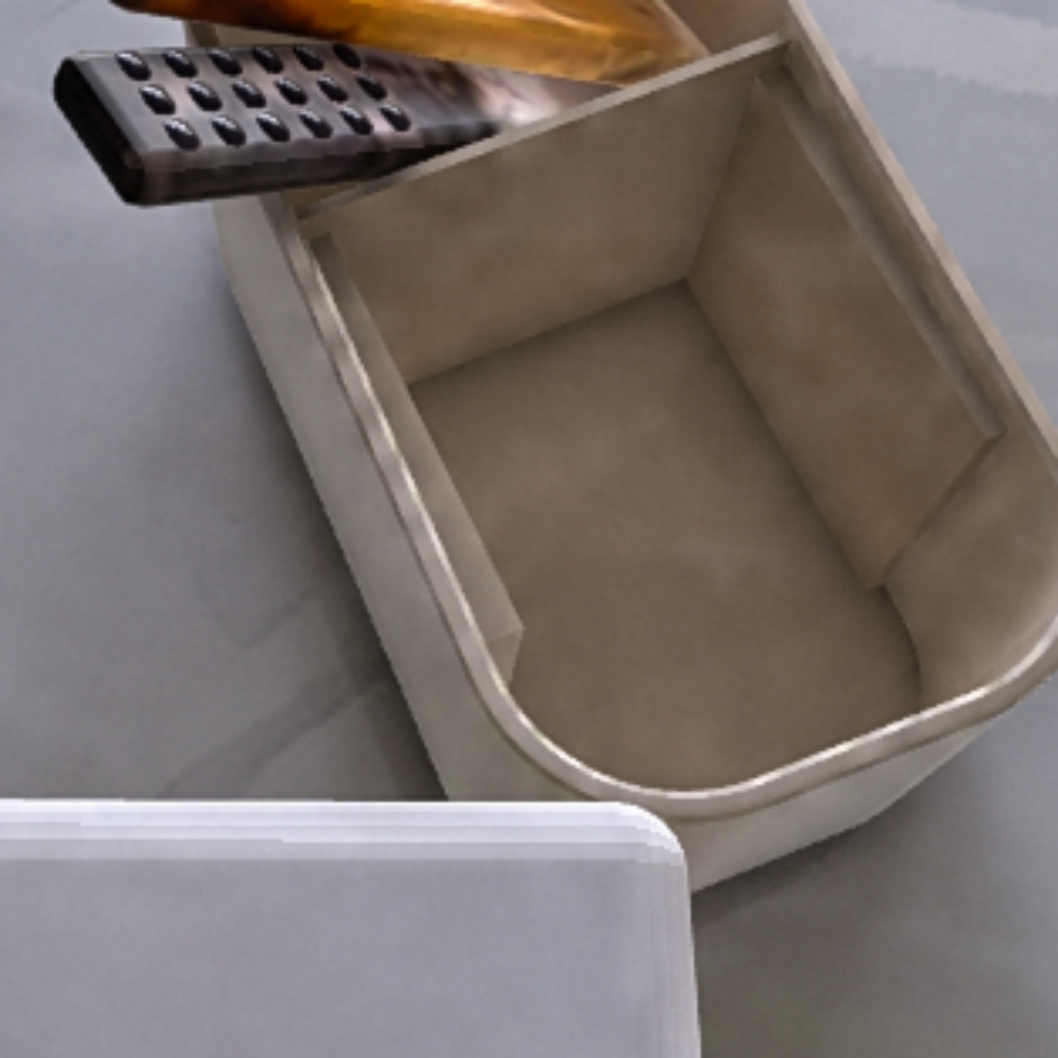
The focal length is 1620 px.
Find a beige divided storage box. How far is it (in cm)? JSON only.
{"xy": [598, 365], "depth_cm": 41.7}
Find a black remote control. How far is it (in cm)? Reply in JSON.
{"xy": [291, 133], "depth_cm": 31.1}
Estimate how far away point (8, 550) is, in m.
0.408
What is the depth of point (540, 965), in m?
0.170
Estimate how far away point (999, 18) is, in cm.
46.1
